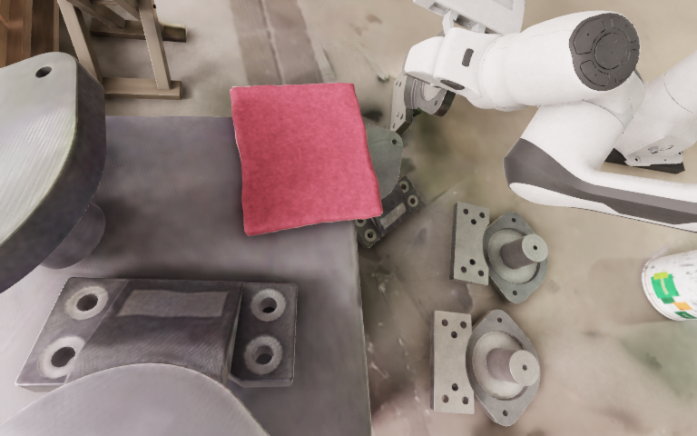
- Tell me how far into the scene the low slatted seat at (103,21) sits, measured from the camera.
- Approximately 0.600 meters.
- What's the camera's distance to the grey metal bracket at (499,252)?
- The depth is 0.630 meters.
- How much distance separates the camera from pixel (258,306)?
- 0.223 meters.
